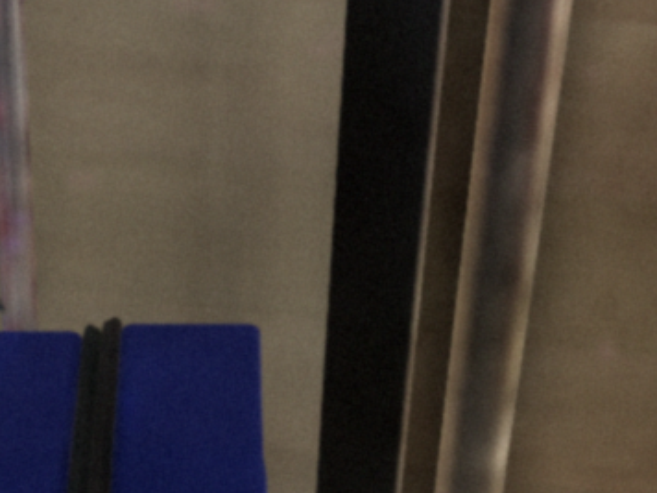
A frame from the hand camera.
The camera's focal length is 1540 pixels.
the surface at <525, 72> depth: 0.250 m
the surface at <154, 432> z distance from camera: 0.100 m
viewer distance to the surface at <558, 336>: 0.300 m
